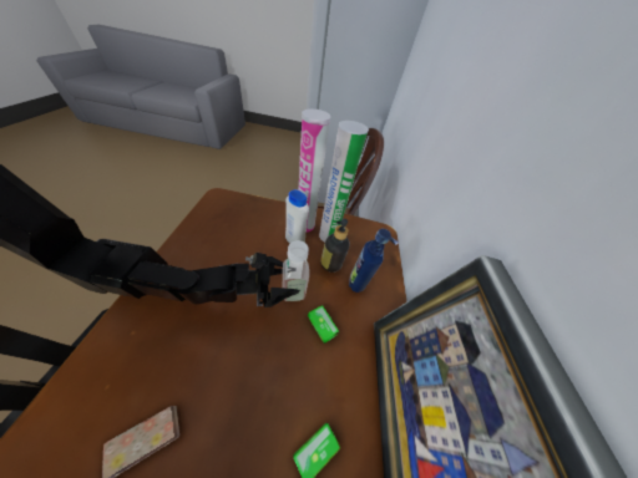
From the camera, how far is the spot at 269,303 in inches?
18.8 inches.
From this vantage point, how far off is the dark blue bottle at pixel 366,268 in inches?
20.8 inches.
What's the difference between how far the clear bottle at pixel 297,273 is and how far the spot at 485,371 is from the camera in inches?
7.0 inches.
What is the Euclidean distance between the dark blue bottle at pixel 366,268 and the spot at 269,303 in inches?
10.1 inches.
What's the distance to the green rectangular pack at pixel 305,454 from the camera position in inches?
15.1 inches.
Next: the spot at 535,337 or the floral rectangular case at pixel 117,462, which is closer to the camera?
The spot at 535,337.
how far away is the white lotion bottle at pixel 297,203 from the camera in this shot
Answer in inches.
22.7 inches.
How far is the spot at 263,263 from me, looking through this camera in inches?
16.7 inches.
